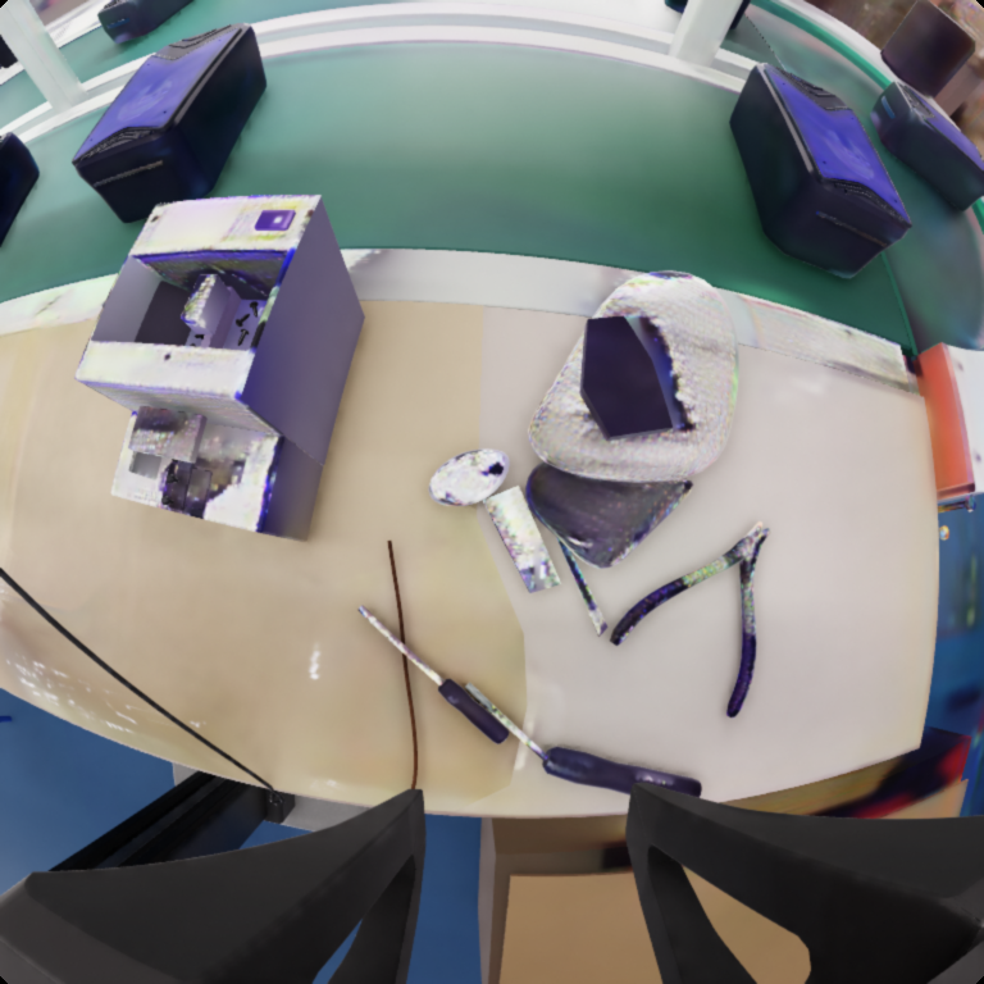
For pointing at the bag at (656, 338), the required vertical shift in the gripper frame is up.
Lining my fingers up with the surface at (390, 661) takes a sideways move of 0.07 m left.
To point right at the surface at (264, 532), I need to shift 0.13 m left and 0.05 m up.
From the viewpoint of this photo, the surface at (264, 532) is 0.23 m away.
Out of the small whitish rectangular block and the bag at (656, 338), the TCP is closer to the small whitish rectangular block.
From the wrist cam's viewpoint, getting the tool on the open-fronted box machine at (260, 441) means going up.
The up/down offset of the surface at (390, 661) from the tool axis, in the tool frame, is 0.04 m down.
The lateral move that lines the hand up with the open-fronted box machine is 0.13 m left.
